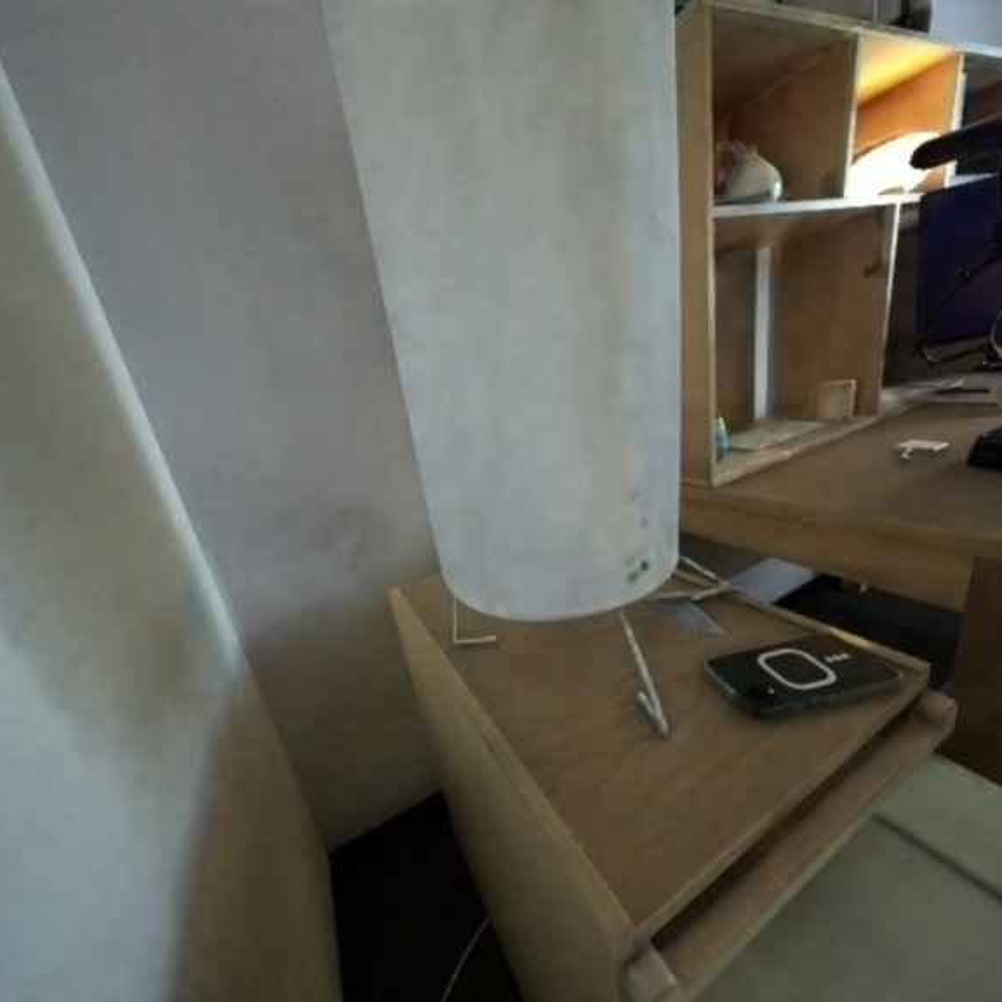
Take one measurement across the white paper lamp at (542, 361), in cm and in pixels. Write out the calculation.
Physical span: about 25.9 cm
Edges: (400, 375), (680, 349)
Span in the image = sqrt((680 - 400)^2 + (375 - 349)^2) = 281 px
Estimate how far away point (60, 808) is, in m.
0.26
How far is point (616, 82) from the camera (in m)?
0.27
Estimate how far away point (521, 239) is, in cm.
29.1
